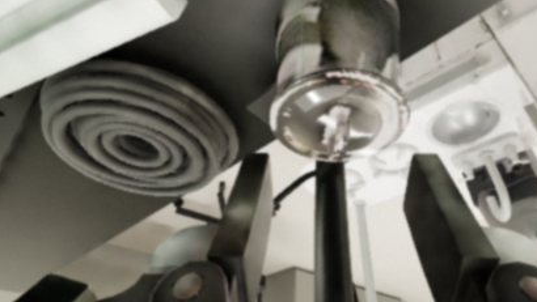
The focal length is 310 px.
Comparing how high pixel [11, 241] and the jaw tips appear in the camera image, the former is lower.
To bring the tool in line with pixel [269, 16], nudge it left.
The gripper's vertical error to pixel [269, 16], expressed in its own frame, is 0.032 m up.
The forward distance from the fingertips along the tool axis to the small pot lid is 0.026 m.
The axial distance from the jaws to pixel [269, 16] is 0.095 m.
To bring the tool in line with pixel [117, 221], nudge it left.
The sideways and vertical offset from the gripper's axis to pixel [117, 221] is 0.240 m left and 0.214 m down.
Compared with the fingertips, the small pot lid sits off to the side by 0.007 m right.
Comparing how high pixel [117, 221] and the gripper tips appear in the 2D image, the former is lower.
